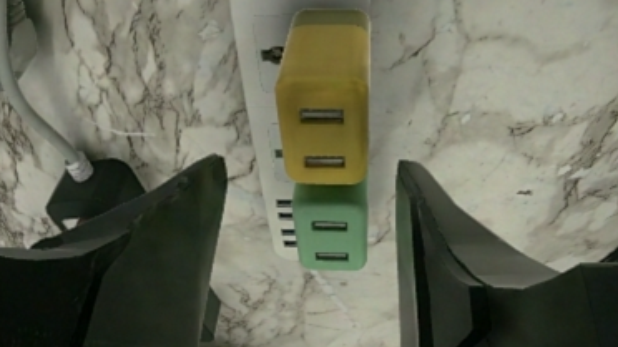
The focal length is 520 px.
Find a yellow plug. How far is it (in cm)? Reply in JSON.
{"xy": [339, 39], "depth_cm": 15.3}
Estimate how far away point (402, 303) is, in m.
0.126
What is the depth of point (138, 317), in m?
0.091
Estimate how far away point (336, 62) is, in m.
0.144
